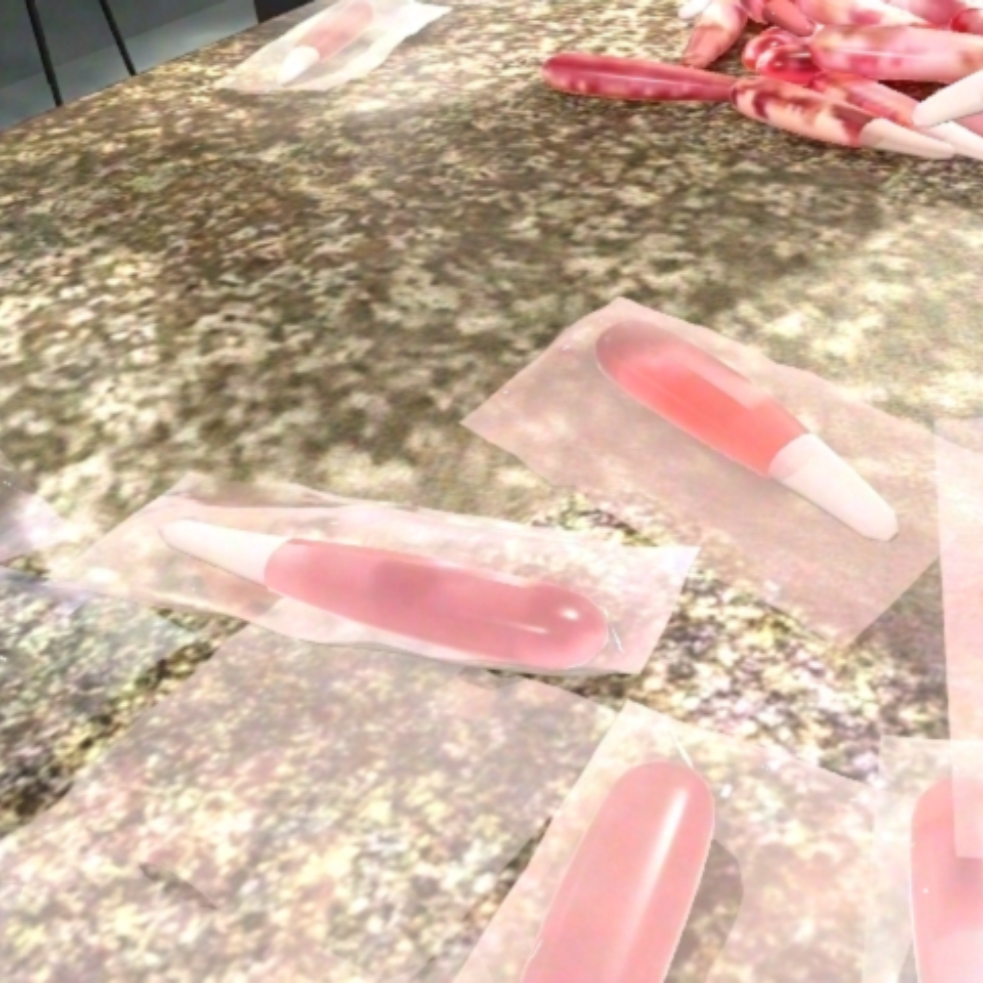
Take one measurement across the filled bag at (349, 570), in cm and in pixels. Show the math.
True size: about 11.2 cm
Endpoints: (106, 532), (667, 621)
Size in pixels = sqrt((667 - 106)^2 + (621 - 532)^2) = 568 px
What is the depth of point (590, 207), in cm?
44.5
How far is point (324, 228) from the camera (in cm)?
45.0
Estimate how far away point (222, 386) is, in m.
0.366
